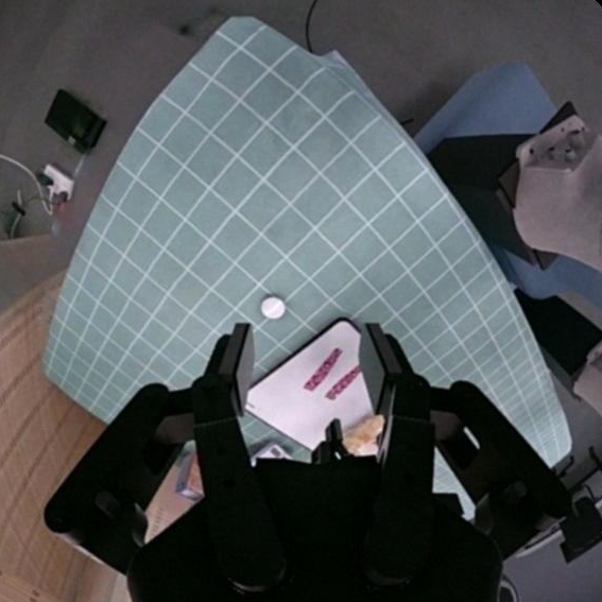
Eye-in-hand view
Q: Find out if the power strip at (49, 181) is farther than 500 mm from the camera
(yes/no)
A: Yes.
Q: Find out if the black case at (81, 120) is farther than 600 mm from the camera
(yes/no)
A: Yes.
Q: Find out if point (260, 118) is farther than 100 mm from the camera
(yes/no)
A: Yes.
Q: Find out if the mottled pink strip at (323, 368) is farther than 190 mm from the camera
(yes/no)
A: Yes.
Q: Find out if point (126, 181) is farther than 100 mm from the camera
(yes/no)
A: Yes.
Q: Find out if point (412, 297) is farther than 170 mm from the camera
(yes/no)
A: Yes.
